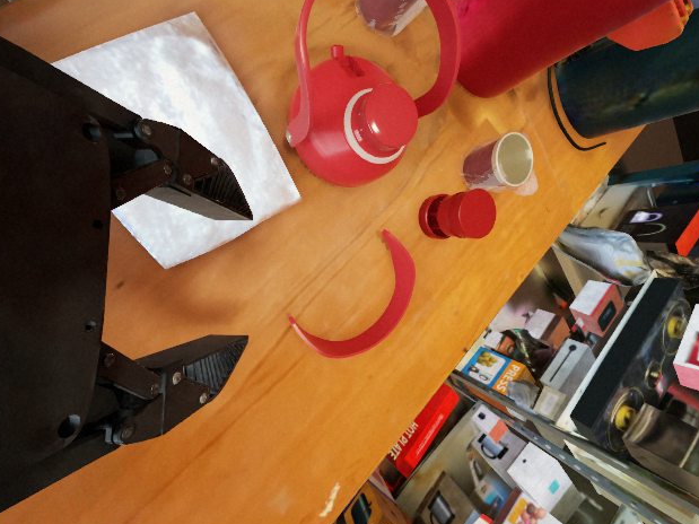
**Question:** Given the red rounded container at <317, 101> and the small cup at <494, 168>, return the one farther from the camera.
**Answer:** small cup

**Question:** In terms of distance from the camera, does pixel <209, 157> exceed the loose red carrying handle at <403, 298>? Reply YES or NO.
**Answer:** NO

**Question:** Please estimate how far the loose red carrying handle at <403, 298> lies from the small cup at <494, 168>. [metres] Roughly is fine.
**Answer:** 0.19

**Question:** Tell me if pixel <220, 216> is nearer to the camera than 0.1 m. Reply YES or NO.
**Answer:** NO

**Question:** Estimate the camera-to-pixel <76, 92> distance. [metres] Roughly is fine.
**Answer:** 0.08

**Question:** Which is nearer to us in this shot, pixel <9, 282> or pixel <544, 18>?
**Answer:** pixel <9, 282>

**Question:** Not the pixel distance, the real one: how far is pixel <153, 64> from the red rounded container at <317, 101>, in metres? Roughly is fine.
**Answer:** 0.14

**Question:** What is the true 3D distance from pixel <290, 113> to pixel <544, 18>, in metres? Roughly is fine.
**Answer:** 0.26

